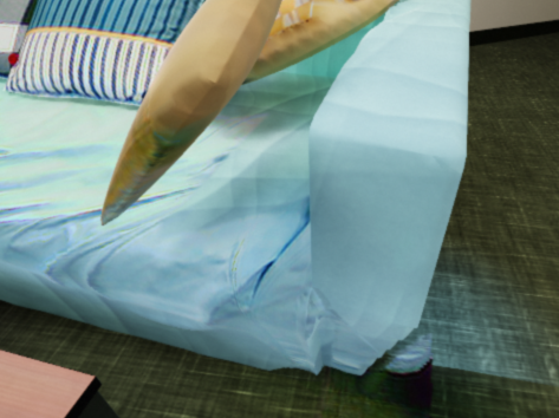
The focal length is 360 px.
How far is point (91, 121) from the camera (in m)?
0.806
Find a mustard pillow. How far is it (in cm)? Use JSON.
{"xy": [174, 109], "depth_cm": 28.7}
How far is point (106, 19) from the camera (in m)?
0.838
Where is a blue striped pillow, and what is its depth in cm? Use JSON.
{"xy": [95, 47], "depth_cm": 82.4}
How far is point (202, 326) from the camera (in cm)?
56.2
